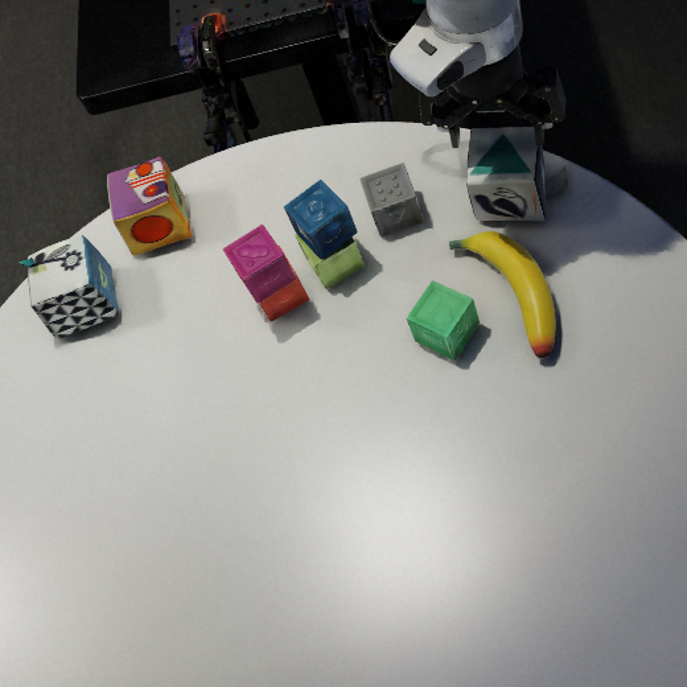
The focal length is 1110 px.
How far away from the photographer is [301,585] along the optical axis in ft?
3.736

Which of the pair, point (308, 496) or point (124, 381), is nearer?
point (308, 496)

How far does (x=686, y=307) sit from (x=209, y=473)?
54.5cm

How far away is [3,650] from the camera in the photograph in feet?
3.877

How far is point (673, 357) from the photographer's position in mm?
1162

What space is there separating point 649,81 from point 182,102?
103.2 centimetres

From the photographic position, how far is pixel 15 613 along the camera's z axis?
1.199 m

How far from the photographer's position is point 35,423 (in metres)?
1.311

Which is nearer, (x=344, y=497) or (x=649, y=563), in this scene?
(x=649, y=563)

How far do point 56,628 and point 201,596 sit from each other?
0.165m

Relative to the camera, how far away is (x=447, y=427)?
1184 millimetres

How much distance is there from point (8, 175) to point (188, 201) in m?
1.300

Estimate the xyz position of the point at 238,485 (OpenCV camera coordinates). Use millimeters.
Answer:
(-115, 155, 1209)

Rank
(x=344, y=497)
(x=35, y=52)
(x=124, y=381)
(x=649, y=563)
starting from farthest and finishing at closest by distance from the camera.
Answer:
(x=35, y=52) → (x=124, y=381) → (x=344, y=497) → (x=649, y=563)

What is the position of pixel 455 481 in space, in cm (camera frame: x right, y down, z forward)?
(11.5, 14.3, 115.4)

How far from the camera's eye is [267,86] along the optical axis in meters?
2.496

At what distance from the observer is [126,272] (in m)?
1.386
